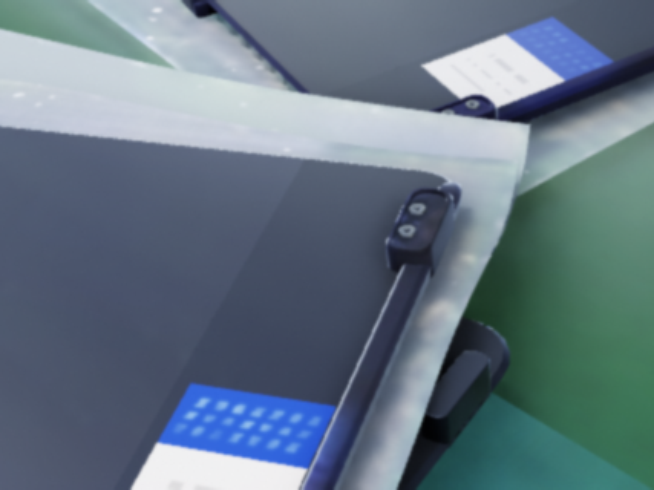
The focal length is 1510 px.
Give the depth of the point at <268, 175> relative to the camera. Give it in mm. 443
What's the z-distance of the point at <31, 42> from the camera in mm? 545
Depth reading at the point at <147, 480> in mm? 352
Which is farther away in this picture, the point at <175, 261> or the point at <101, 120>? point at <101, 120>
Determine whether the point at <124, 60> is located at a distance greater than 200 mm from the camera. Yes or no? Yes.
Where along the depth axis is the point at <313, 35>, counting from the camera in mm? 556
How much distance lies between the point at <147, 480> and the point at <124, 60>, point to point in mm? 217
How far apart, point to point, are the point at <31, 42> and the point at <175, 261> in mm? 164
